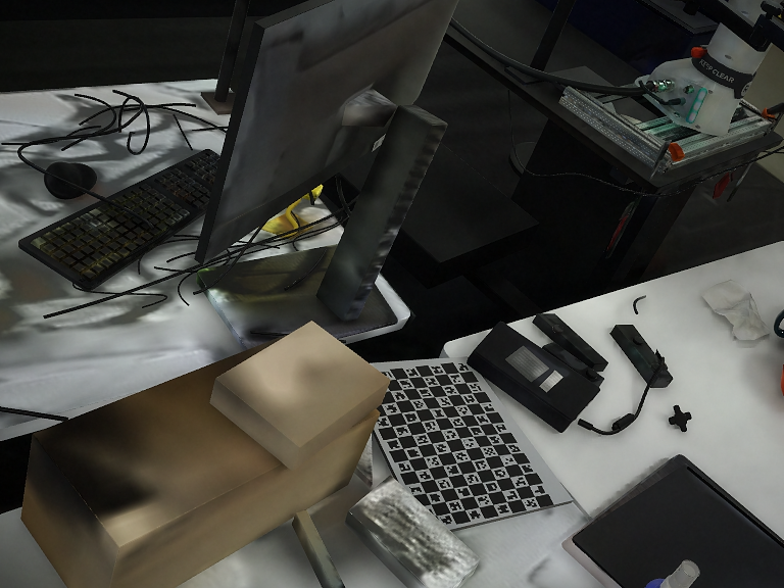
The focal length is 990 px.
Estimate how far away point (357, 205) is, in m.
1.40
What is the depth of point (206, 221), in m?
1.17
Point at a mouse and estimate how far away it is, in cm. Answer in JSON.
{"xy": [65, 169], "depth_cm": 154.6}
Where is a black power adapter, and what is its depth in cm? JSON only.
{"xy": [502, 350], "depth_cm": 152.7}
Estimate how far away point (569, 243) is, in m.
2.85
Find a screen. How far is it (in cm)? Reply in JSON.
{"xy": [383, 54], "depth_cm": 127.4}
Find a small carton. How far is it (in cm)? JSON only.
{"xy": [284, 385], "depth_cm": 111.8}
